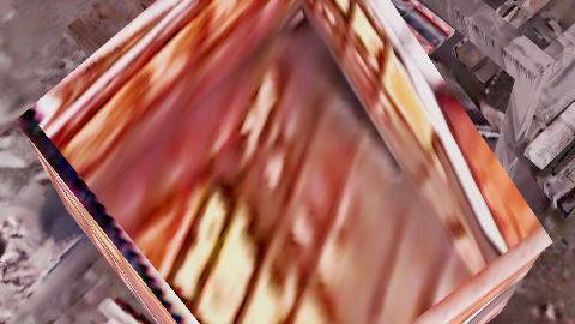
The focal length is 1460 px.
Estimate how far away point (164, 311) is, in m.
2.08
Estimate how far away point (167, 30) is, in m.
2.27
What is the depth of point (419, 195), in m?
2.38
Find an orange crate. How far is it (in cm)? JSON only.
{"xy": [169, 144], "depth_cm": 246.8}
